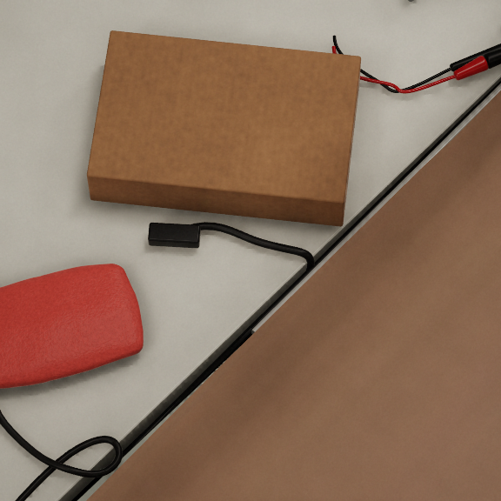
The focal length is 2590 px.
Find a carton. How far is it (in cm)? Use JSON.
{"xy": [191, 116], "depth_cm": 201.8}
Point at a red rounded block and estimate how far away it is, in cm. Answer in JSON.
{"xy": [98, 304], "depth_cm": 197.1}
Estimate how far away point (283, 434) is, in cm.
195.3
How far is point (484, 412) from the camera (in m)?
1.964
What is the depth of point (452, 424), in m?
1.960
